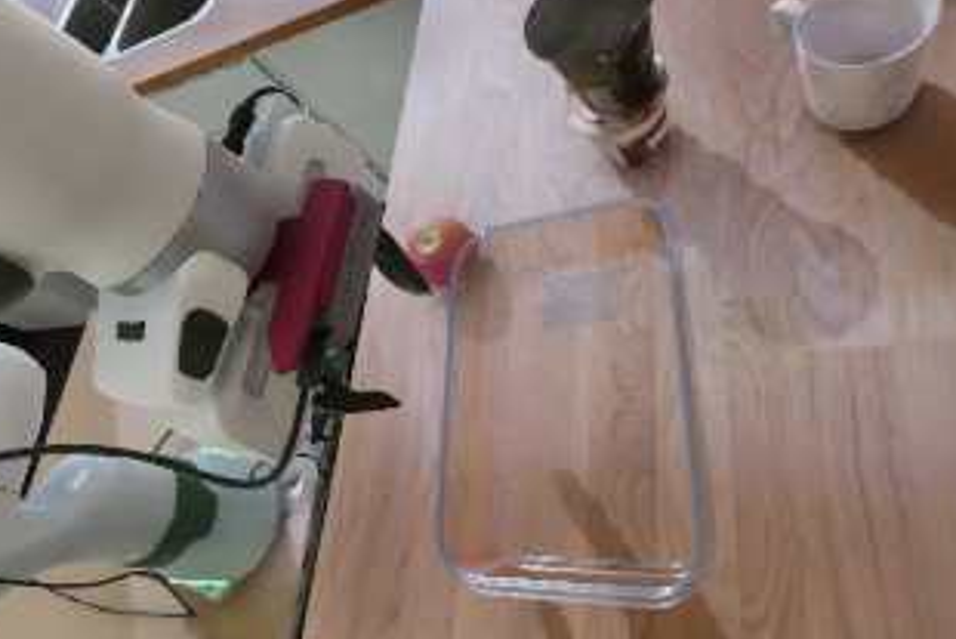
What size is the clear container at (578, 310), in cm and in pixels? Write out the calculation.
Real size: about 27.8 cm
Edges: (575, 207), (575, 601)
Apparent size = 601 - 207 = 394 px
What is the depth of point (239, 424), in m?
0.304
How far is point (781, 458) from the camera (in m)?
0.415
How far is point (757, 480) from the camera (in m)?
0.417
